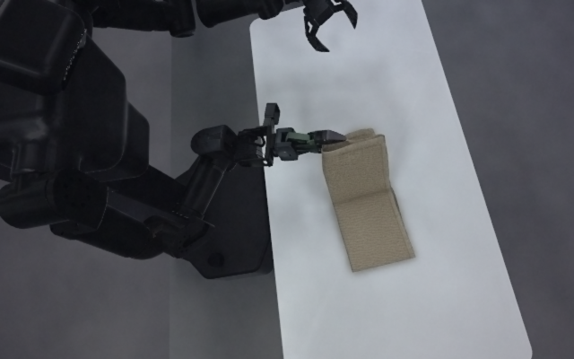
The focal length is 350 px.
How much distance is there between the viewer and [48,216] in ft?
1.84

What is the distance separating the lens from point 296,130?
1.10m

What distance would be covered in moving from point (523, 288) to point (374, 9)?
1.33 metres

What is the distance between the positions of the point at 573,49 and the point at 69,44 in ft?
7.40

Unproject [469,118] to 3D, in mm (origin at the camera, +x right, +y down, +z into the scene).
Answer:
(945, -313, 1795)

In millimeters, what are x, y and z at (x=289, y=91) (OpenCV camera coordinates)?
(7, -294, 1154)

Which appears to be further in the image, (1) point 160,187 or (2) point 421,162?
(1) point 160,187

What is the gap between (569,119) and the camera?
1.69 m

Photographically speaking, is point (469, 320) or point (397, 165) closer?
point (469, 320)

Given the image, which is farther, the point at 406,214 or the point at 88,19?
the point at 406,214

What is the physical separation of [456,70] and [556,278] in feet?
3.68

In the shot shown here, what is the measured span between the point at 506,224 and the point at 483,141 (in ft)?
1.40

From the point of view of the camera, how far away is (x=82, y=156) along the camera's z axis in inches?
26.10

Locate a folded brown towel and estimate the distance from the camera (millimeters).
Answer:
(354, 180), 919 millimeters

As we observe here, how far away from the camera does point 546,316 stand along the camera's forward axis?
147.3 cm

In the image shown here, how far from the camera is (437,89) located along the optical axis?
1.04m

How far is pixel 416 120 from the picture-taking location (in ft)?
3.37

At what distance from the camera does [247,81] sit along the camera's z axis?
2150 mm
